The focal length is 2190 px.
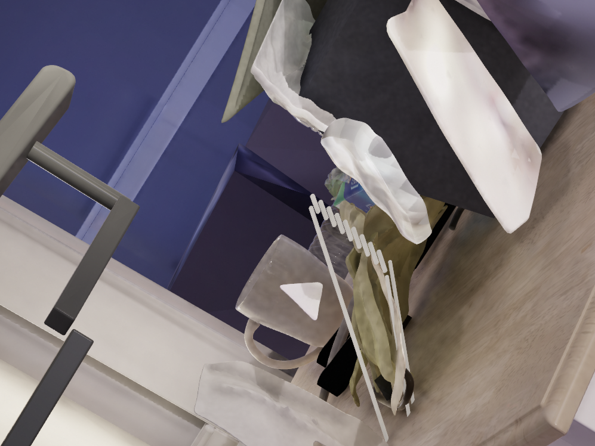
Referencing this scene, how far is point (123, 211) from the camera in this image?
1695 millimetres

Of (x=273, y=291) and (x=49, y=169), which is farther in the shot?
(x=273, y=291)

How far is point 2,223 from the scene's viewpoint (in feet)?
8.88

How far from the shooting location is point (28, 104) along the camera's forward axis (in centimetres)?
171.9

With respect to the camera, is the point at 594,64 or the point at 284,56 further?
the point at 284,56

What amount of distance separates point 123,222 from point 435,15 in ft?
0.97

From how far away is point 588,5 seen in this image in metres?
1.56

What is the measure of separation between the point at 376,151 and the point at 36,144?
0.975 feet

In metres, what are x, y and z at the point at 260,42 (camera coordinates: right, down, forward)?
(-0.032, -0.158, 1.921)

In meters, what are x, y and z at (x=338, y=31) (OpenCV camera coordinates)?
(0.035, -0.163, 1.869)

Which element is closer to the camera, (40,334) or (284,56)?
(284,56)

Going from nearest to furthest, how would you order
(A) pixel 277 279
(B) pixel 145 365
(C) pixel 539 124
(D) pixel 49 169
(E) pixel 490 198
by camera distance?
(E) pixel 490 198
(D) pixel 49 169
(C) pixel 539 124
(A) pixel 277 279
(B) pixel 145 365

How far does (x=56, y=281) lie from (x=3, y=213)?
108 millimetres

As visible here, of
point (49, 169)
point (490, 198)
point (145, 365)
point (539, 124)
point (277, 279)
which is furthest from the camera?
point (145, 365)

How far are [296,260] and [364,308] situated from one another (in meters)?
0.52

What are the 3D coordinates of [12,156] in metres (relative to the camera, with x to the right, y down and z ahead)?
(-0.217, -0.051, 1.672)

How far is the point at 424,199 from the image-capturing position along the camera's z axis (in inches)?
77.39

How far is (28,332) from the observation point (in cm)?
276.2

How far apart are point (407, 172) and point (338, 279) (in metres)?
0.46

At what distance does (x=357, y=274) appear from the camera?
5.888ft

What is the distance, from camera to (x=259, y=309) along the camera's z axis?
7.576 feet

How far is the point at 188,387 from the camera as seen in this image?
9.050ft

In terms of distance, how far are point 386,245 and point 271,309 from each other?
39.4 cm
